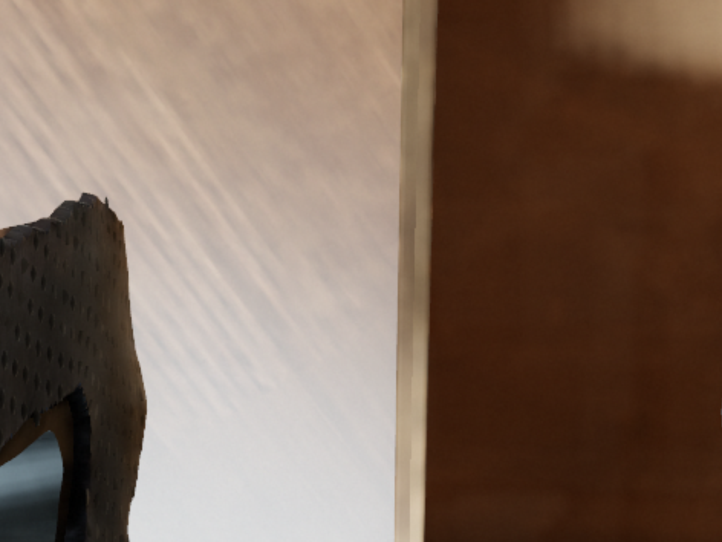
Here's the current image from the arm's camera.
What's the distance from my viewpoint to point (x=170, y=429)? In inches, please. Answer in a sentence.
The camera is 7.2 inches from point (x=170, y=429).

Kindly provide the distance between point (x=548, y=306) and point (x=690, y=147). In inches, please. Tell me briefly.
Close to 1.1 inches.

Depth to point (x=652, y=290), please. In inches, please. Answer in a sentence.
The camera is 6.7 inches from point (x=652, y=290).

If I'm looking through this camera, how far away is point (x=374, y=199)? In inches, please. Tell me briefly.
Looks like 6.7 inches.

